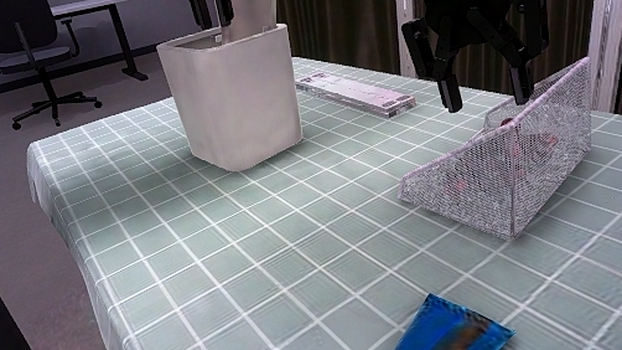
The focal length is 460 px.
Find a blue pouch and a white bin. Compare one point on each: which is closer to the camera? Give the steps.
Blue pouch: at (430, 339), depth ≈ 29.4 cm
White bin: at (223, 92), depth ≈ 55.2 cm
Comparison: 29.4 < 55.2
Closer to the camera: blue pouch
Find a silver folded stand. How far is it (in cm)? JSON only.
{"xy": [394, 106], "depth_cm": 69.3}
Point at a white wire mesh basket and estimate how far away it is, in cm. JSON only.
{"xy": [535, 103], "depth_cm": 38.2}
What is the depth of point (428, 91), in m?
0.771
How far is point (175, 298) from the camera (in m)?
0.399
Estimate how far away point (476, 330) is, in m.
0.307
